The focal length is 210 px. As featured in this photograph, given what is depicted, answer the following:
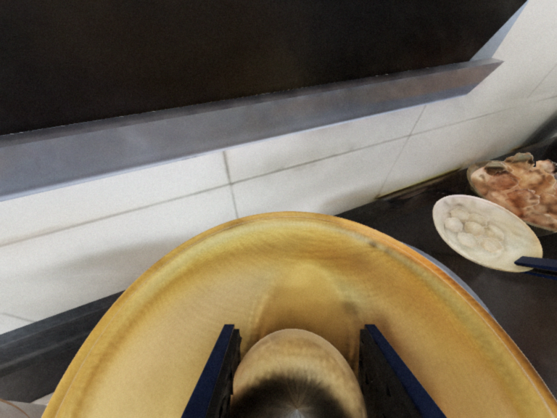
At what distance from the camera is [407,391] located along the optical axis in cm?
5.1

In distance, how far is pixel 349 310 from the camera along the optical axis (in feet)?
0.32

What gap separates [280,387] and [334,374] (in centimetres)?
1.6

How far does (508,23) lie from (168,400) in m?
0.37

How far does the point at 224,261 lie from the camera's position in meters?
0.12

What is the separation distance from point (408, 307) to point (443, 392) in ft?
0.10

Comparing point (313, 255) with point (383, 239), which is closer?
point (313, 255)

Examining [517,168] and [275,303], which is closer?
[275,303]

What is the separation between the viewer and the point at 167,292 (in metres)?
0.12

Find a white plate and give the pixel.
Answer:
(512, 230)

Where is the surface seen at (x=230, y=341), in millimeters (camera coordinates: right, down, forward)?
(-16, 43, 68)

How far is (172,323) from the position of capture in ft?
0.32

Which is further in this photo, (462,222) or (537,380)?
(462,222)

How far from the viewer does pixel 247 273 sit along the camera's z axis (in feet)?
0.37

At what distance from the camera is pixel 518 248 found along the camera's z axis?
0.38 metres

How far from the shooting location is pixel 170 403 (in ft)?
0.25

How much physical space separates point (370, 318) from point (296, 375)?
4.9 centimetres

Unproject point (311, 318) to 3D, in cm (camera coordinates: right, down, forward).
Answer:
(1.5, 4.9, 9.4)
